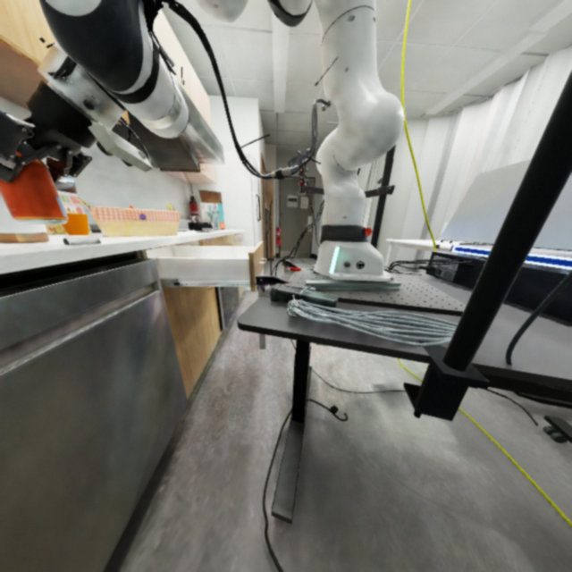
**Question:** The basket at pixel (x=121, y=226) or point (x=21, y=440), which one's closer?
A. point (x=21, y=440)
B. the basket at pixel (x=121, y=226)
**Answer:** A

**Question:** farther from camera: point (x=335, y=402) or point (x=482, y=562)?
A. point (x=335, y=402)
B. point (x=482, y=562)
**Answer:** A

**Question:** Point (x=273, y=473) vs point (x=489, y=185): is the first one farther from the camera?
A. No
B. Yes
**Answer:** B

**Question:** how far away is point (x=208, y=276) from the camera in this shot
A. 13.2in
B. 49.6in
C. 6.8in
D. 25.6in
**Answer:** D

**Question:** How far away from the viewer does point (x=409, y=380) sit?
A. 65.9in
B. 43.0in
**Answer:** B

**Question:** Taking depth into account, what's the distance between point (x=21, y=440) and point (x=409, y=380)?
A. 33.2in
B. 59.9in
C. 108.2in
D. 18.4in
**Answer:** B

